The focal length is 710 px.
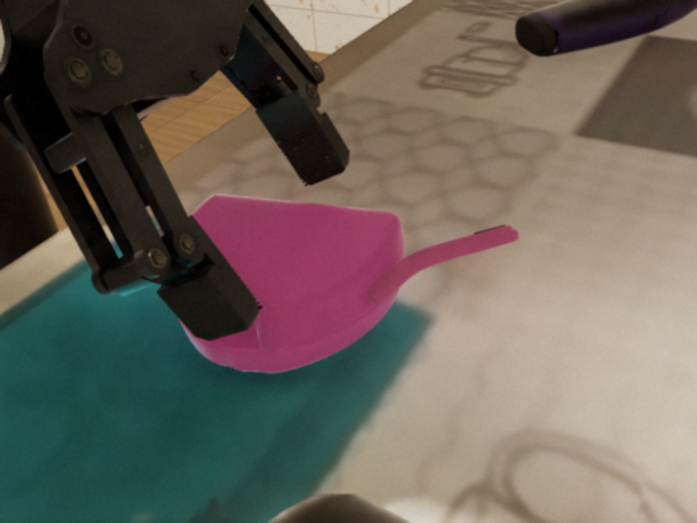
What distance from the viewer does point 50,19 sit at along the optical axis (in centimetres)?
15.4

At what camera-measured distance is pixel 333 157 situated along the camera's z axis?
9.04 inches

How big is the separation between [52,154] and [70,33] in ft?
0.08

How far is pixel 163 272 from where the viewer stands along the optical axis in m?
0.15

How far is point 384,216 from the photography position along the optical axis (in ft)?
0.72

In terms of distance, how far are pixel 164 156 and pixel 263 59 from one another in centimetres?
197.6

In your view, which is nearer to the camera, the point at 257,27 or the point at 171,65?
the point at 171,65

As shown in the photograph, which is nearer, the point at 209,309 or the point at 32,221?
the point at 209,309

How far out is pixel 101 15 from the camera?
0.15m

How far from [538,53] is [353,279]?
0.23 m

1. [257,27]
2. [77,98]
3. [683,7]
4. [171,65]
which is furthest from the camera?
[683,7]

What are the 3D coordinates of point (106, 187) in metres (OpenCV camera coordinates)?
(-0.051, -0.015, 0.148)

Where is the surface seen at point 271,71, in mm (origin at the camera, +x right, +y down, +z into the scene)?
(-24, -58, 217)

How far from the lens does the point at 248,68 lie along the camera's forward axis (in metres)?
0.22

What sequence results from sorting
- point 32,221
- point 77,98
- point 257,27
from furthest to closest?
point 32,221, point 257,27, point 77,98

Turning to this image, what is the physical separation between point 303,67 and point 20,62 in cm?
9.1

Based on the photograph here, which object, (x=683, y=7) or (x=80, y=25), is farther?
(x=683, y=7)

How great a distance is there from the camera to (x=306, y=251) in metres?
0.21

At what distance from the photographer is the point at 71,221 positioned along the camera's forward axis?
0.16 metres

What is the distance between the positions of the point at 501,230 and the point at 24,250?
0.42 m

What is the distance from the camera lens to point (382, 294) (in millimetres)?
197

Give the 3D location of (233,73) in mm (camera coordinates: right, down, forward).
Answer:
(-36, -59, 220)
